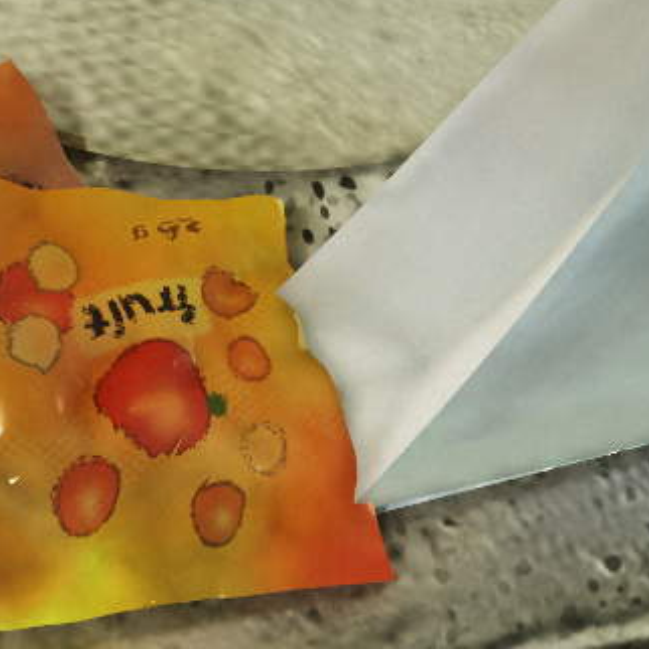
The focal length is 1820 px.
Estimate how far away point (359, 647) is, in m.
0.44
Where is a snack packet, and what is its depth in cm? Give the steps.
Pixel: (196, 456)
Edge pixels: (132, 193), (186, 602)
Apparent size = √((186 − 132)² + (602 − 193)²) = 413 px
True size ≈ 10.3 cm
Distance from the camera = focal length × true size / apparent size = 1820 × 10.3 / 413 = 45.4 cm
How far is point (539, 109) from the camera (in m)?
0.34
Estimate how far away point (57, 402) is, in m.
0.42
